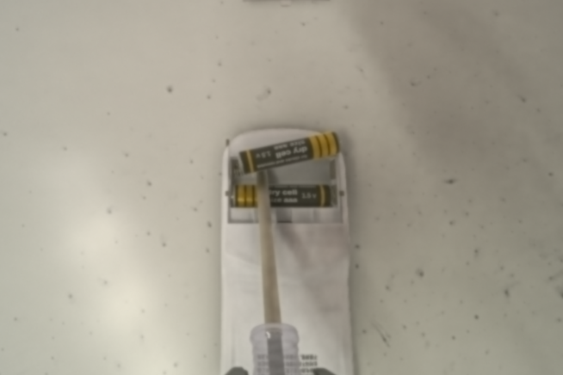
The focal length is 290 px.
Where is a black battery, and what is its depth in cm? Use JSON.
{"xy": [286, 199], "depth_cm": 12.1}
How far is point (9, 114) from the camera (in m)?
0.146
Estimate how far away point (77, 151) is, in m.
0.143
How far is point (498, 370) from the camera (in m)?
0.125
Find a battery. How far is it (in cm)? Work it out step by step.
Position in the image: (312, 147)
Endpoints: (239, 163), (339, 141)
Size in the image = sqrt((339 - 239)**2 + (163 - 141)**2) = 102 px
Real size ~ 4.2 cm
Distance from the camera = focal length * real size / size in the image = 290 * 4.2 / 102 = 11.9 cm
